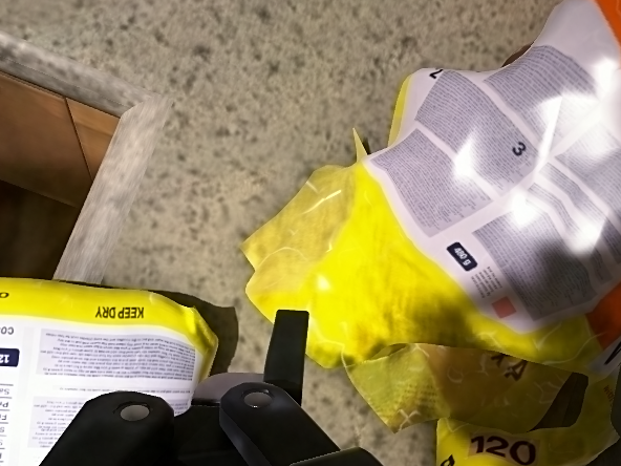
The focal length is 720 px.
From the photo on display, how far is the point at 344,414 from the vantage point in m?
0.37

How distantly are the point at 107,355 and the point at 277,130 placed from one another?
14.4 cm

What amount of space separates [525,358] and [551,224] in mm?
59

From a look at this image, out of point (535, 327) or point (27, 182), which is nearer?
point (535, 327)

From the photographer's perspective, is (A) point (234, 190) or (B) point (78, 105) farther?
(B) point (78, 105)

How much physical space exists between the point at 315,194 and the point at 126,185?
95mm

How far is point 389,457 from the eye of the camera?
0.37 meters

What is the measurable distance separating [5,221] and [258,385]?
114.6 centimetres

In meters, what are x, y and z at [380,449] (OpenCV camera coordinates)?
(0.036, 0.111, 0.370)

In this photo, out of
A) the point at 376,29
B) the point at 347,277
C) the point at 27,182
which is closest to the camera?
the point at 347,277

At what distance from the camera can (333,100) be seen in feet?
1.27

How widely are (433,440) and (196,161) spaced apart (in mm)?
190

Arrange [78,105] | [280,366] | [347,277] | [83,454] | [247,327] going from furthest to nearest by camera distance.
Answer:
[78,105] > [247,327] > [347,277] > [280,366] > [83,454]

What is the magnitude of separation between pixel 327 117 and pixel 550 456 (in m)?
0.20

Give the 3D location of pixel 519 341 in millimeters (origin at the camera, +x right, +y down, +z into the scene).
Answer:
(88, 46, 303)

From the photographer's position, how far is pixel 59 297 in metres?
0.32

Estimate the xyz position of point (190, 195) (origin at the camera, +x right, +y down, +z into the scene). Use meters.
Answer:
(-0.061, -0.019, 0.363)

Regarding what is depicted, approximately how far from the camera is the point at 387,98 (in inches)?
15.52

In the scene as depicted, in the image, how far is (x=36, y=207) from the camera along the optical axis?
117.1 centimetres

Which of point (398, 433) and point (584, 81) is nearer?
point (584, 81)

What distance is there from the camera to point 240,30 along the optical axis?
1.245 feet

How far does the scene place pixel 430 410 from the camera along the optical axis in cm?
37.6

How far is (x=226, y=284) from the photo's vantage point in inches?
14.25
